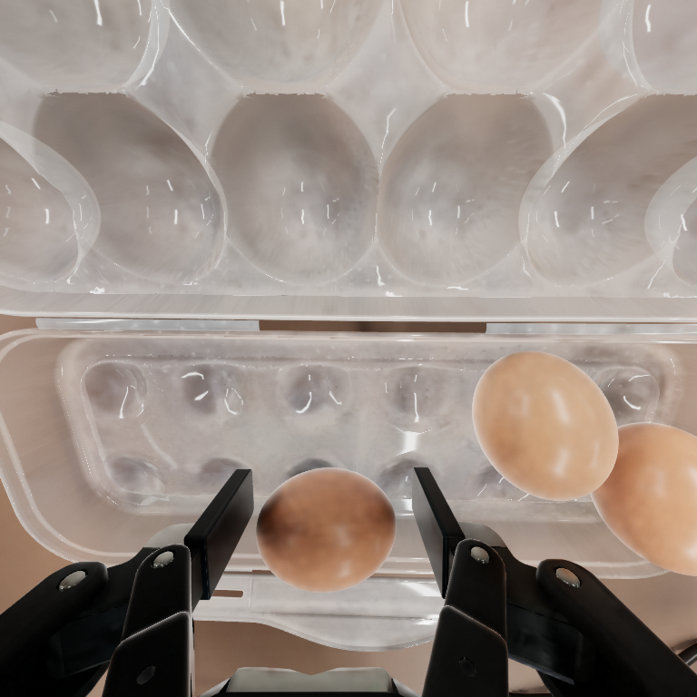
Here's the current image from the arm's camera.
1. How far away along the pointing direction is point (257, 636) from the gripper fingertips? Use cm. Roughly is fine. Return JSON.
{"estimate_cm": 3}
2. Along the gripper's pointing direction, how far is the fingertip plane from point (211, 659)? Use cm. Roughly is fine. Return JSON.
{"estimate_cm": 3}
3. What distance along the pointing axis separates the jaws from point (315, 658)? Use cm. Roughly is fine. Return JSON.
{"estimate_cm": 3}
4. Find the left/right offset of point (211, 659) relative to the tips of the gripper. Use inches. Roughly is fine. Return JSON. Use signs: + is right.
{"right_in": -3}
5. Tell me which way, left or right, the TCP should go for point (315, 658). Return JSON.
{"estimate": "left"}
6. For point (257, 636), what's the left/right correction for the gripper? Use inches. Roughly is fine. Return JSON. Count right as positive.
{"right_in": -2}
